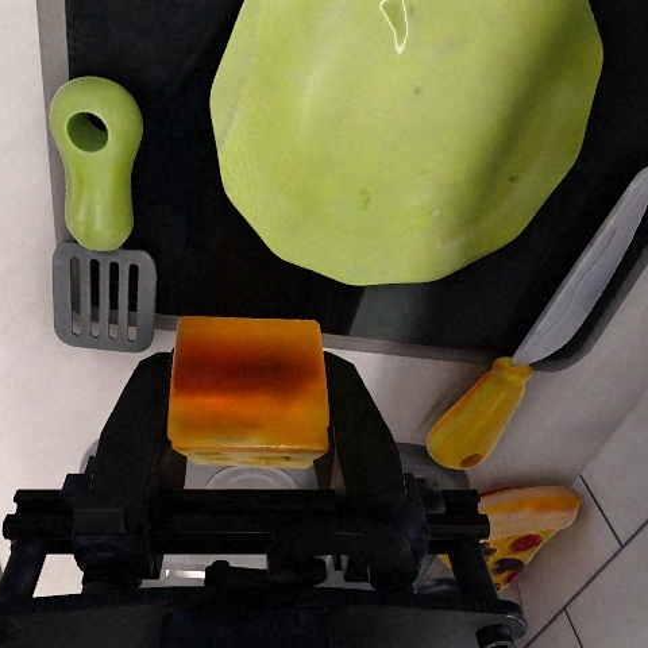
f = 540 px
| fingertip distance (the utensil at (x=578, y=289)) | 0.116 m |
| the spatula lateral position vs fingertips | left 0.043 m |
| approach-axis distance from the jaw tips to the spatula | 0.030 m |
